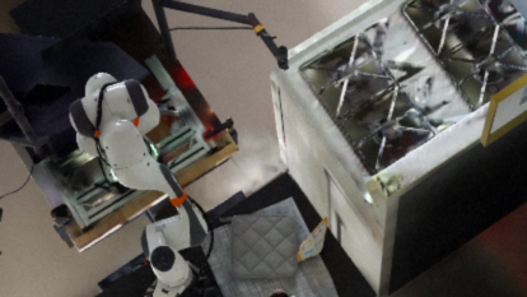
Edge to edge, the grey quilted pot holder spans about 0.21 m.
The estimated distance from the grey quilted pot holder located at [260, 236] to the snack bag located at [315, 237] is 0.22 m.
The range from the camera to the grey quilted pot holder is 4.46 m.
